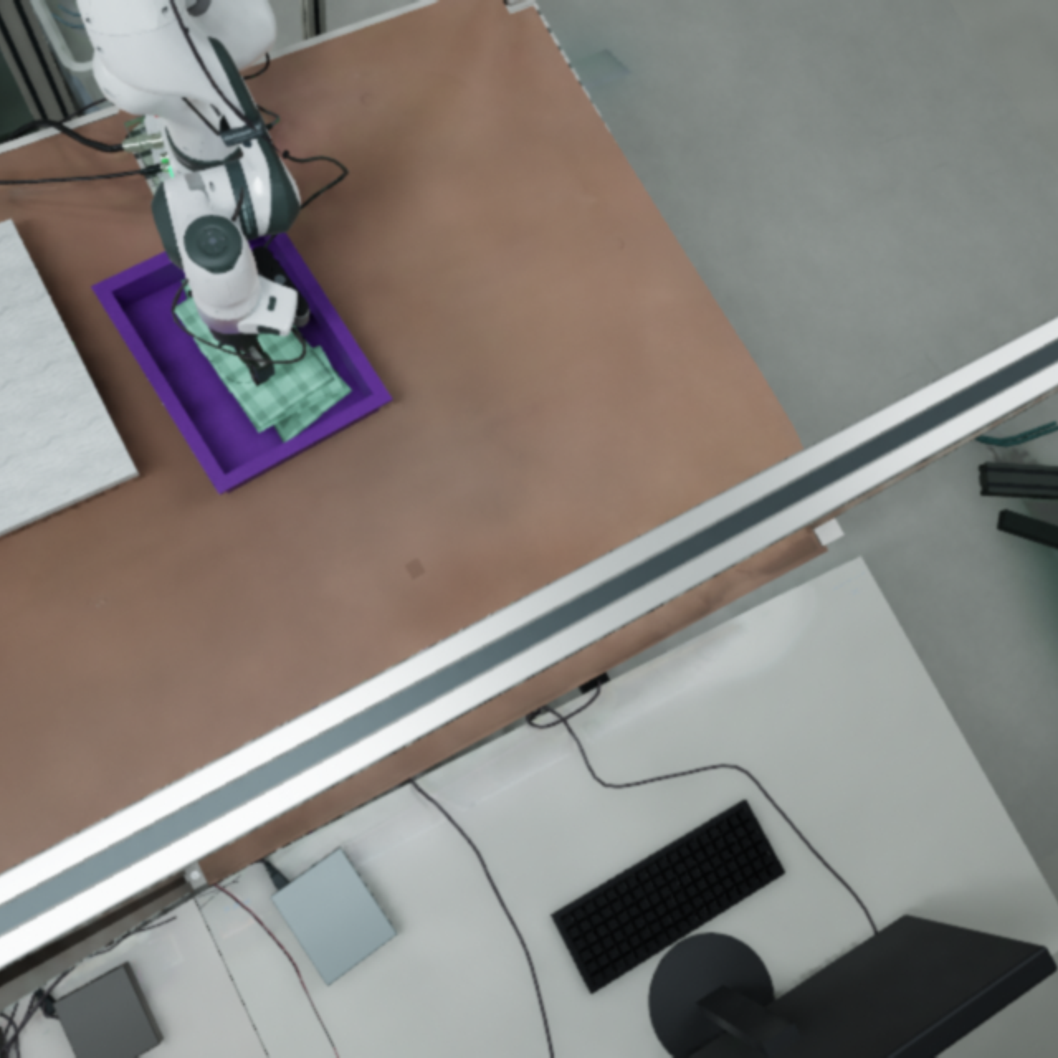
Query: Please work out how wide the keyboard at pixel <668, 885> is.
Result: 0.4 ft
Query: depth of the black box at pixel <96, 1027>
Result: 4.9 ft
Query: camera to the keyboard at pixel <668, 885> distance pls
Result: 5.6 ft
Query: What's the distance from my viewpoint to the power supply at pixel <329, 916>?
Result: 5.2 ft
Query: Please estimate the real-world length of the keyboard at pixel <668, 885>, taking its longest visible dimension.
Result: 1.2 ft
